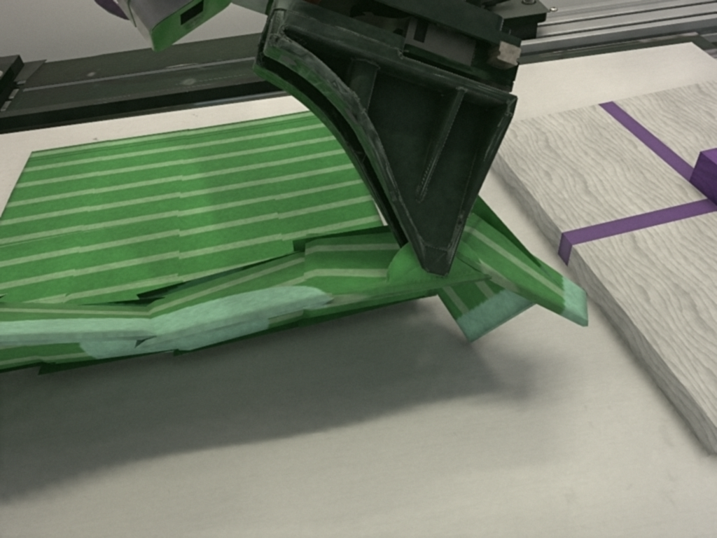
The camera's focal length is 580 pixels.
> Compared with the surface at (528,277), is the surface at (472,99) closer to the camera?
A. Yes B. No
A
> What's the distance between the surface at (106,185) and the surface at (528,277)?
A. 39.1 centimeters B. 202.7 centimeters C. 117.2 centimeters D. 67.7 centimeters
A
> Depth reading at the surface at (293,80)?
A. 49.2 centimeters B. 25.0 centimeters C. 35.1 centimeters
B
